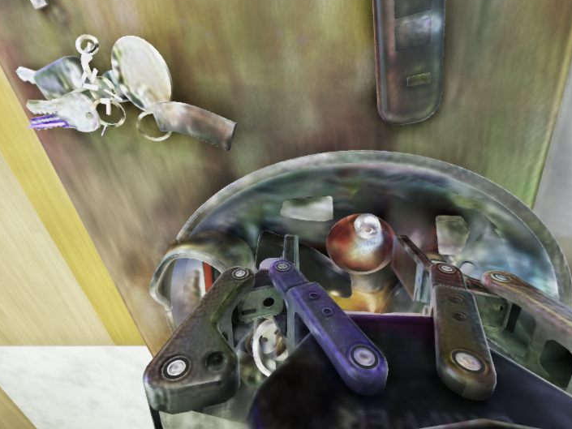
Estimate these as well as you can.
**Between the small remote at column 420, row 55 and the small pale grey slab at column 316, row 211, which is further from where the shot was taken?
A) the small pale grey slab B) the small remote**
A

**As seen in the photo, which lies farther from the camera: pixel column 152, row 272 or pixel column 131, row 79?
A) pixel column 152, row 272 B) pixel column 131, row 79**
A

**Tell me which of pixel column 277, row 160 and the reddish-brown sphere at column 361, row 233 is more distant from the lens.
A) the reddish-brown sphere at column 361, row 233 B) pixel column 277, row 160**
B

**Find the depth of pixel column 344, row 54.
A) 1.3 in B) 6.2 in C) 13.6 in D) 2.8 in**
B

